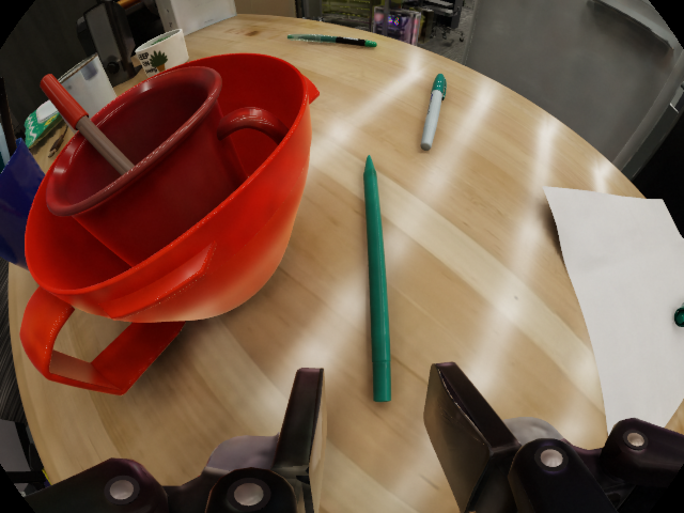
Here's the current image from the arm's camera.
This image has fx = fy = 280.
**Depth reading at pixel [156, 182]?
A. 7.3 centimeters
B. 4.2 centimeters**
A

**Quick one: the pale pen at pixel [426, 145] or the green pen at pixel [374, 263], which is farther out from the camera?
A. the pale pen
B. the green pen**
A

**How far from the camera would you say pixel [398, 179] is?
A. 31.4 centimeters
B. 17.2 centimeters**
B

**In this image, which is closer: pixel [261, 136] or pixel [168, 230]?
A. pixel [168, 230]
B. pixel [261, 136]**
A

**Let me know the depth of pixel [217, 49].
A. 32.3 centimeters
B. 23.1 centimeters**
A

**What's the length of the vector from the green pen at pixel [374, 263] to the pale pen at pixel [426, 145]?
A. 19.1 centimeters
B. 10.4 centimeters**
B

